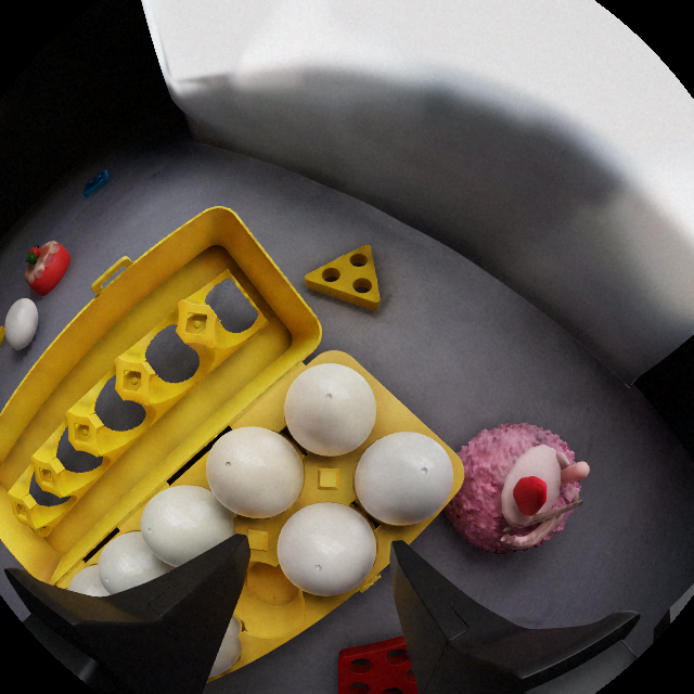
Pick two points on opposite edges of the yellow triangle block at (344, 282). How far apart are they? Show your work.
Actual span ≈ 4.4 cm
Edge pixels: (310, 288), (376, 277)
Apparent span = sqrt((376 - 310)^2 + (288 - 277)^2) = 67 px
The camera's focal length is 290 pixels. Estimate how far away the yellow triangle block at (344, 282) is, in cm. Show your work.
Depth = focal length * actual span / apparent span = 290 * 4.4 / 67 = 19.0 cm
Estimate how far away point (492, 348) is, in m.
0.17
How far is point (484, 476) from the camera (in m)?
0.11
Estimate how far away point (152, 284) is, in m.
0.14
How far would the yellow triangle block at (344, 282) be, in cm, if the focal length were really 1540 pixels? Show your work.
Depth = focal length * actual span / apparent span = 1540 * 4.4 / 67 = 101.1 cm
